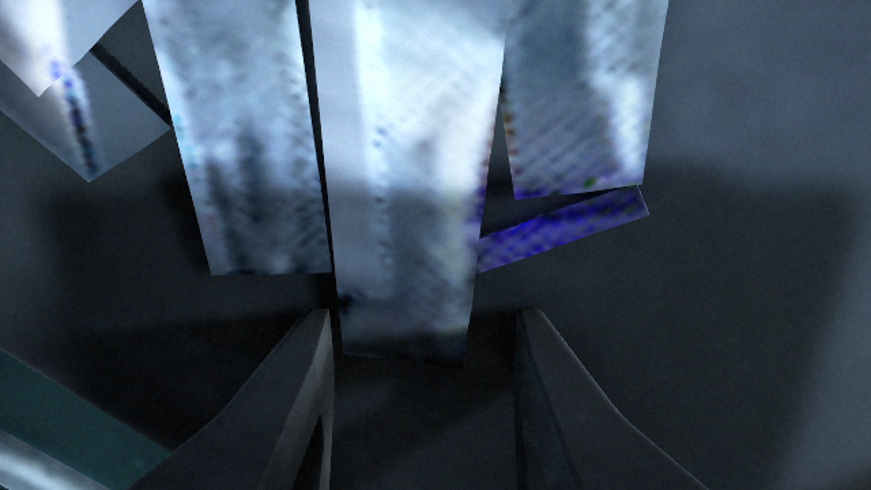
Right or left: which way to slide the gripper toward point (44, 466)? Tell me briefly.

left

How much reach is still needed along the approach axis to get level with point (33, 440)? Tell me briefly.

Approximately 21.0 centimeters.

Figure out whether point (33, 440) lies left or right of the hand. Answer in a sentence.

The answer is left.

What's the fingertip-to-target distance if the target is point (57, 415)? Tell me briefly.

roughly 36.7 centimeters

how far ahead of the gripper tips is point (44, 466) along its axis
Tell me briefly.

Roughly 20.4 centimeters.

